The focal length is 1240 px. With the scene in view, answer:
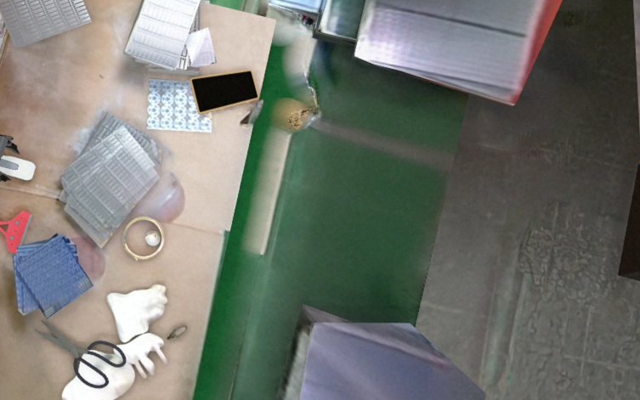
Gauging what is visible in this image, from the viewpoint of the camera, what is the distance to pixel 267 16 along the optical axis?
3118 mm

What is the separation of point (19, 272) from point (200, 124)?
55.8 centimetres

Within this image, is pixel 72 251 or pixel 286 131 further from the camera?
pixel 286 131

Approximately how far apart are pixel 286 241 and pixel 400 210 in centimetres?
30.5

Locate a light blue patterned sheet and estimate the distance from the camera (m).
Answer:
(171,113), 2.979 m

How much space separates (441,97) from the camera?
3.177 m

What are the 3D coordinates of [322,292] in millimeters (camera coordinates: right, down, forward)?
(6, 229, 3048)

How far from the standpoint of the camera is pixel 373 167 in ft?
10.226

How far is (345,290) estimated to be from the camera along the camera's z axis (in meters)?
3.060

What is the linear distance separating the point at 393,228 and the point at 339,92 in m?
0.370

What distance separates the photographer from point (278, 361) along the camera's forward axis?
9.857 ft

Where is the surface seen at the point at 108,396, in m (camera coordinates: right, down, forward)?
(-0.488, 0.452, 2.847)

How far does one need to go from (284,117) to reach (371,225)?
348 millimetres

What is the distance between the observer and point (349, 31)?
121.47 inches

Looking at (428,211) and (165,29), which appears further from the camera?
(428,211)

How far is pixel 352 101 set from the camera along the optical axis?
313.0 cm

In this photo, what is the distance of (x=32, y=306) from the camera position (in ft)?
9.169

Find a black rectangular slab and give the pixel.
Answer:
(220, 95)
